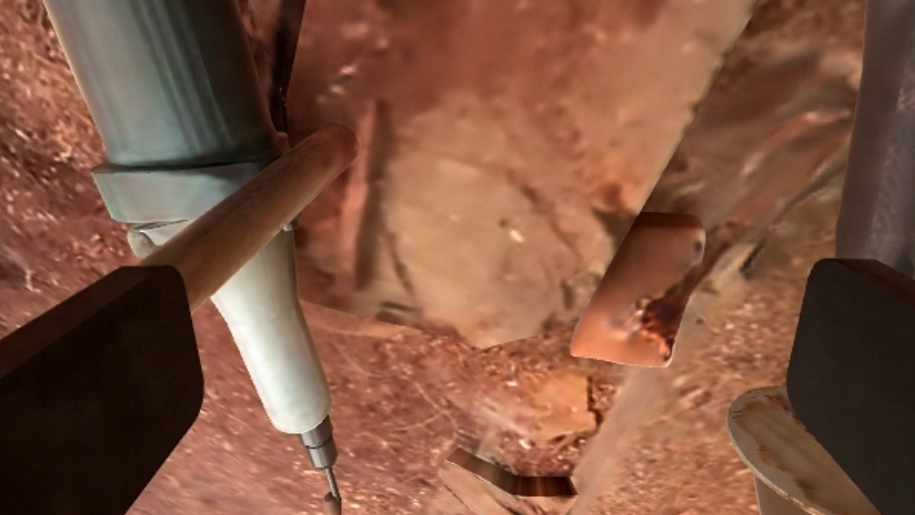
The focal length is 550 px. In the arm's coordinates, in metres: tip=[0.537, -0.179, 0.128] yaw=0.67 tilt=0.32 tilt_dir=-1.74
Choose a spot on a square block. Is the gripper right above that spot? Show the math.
Square block: at (445, 19)
Where the gripper would land: (577, 68)
Gap right in the image ≈ -0.049 m
Gap up in the image ≈ 0.014 m
Image right, in the arm's axes = (cos(yaw), sin(yaw)) = (cos(0.67), sin(0.67)) = (0.784, 0.621)
Image up, in the arm's axes = (-sin(yaw), cos(yaw)) = (-0.621, 0.784)
Move = gap right * image right + gap up * image up = -0.049 * (0.784, 0.621) + 0.014 * (-0.621, 0.784) = (-0.047, -0.019) m
New position = tip + move = (0.537, -0.179) + (-0.047, -0.019) = (0.490, -0.198) m
Length of the move = sqrt((-0.047)^2 + (-0.019)^2) = 0.051 m
Lined up (within 0.02 m)? 0.051 >= 0.02, so no
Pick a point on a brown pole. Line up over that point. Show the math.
Brown pole: at (214, 254)
Where the gripper would land: (577, 68)
Gap right in the image ≈ -0.089 m
Gap up in the image ≈ -0.033 m
Image right, in the arm's axes = (cos(yaw), sin(yaw)) = (cos(0.67), sin(0.67)) = (0.784, 0.621)
Image up, in the arm's axes = (-sin(yaw), cos(yaw)) = (-0.621, 0.784)
Move = gap right * image right + gap up * image up = -0.089 * (0.784, 0.621) + (-0.033) * (-0.621, 0.784) = (-0.049, -0.081) m
New position = tip + move = (0.537, -0.179) + (-0.049, -0.081) = (0.488, -0.260) m
Length of the move = sqrt((-0.049)^2 + (-0.081)^2) = 0.095 m
Lined up before moving (within 0.02 m)? 0.095 >= 0.02, so no
